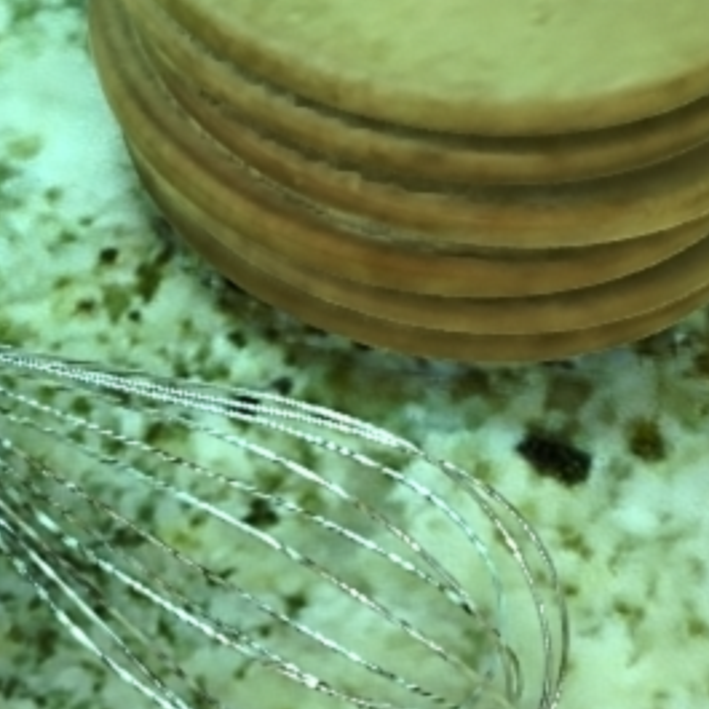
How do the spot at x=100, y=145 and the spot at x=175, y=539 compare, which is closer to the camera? The spot at x=175, y=539
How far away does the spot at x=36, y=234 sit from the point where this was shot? Approximately 0.506 m
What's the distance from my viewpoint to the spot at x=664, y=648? Approximately 0.449 m
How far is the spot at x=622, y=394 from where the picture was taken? Approximately 0.493 m
